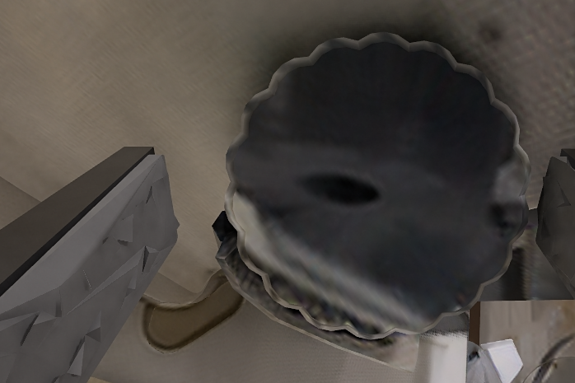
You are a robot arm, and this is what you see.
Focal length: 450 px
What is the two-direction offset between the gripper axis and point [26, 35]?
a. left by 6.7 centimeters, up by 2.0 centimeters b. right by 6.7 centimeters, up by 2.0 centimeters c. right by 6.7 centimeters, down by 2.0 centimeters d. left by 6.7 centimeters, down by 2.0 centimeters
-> a.
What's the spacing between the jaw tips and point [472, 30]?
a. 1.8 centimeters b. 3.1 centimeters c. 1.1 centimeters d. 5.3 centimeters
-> b.
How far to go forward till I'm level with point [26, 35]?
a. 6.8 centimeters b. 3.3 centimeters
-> b.
